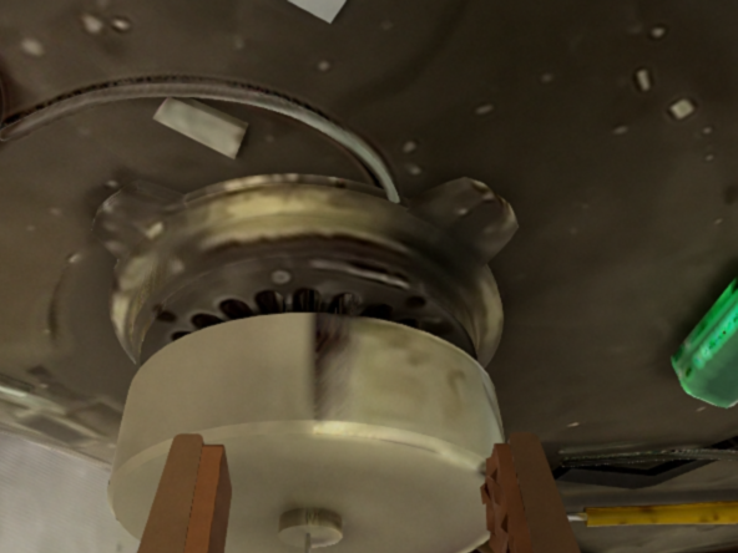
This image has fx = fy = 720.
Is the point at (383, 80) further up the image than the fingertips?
Yes

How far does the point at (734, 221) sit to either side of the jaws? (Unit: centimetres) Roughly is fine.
Right 10 centimetres

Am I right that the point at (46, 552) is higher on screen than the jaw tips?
No

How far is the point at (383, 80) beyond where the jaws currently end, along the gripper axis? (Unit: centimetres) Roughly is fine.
8 centimetres

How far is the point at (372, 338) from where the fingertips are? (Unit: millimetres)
60 millimetres

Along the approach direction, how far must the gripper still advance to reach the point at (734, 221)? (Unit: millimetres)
92 millimetres

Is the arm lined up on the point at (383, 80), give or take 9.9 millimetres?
No

